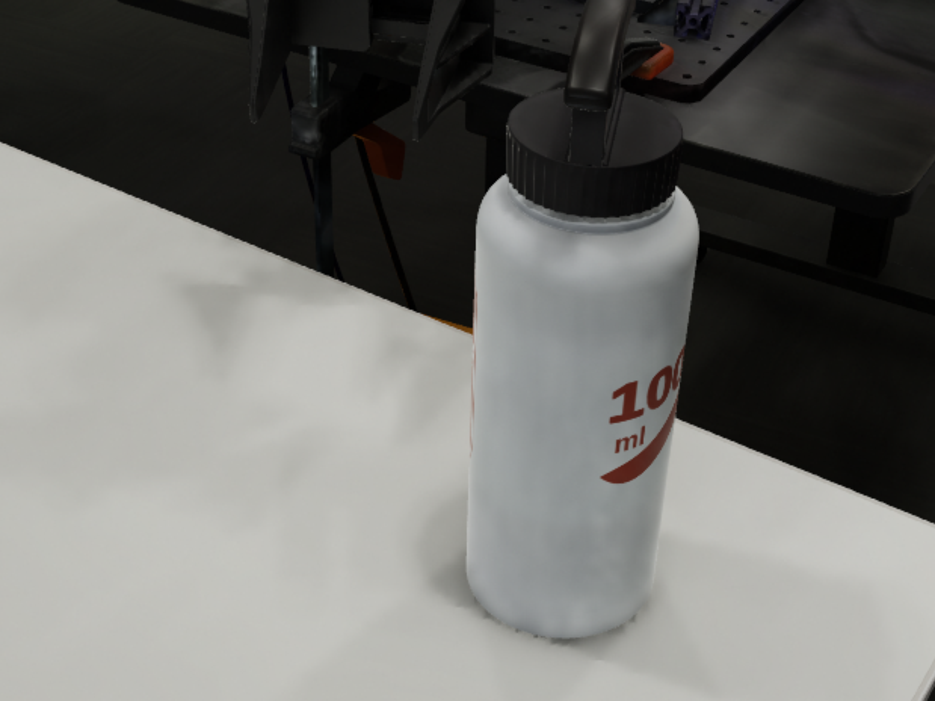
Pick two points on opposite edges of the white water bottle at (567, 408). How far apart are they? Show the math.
Actual size ≈ 8.7 cm
Opposite edges: (471, 401), (675, 416)
Size in pixels = √((675 - 471)² + (416 - 401)²) = 205 px
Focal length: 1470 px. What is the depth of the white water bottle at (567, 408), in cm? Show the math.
Depth = focal length × actual size / size in pixels = 1470 × 8.7 / 205 = 62.4 cm
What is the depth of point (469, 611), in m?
0.686
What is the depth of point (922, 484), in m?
1.923
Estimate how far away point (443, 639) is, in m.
0.670
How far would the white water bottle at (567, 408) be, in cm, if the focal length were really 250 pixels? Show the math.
Depth = focal length × actual size / size in pixels = 250 × 8.7 / 205 = 10.6 cm
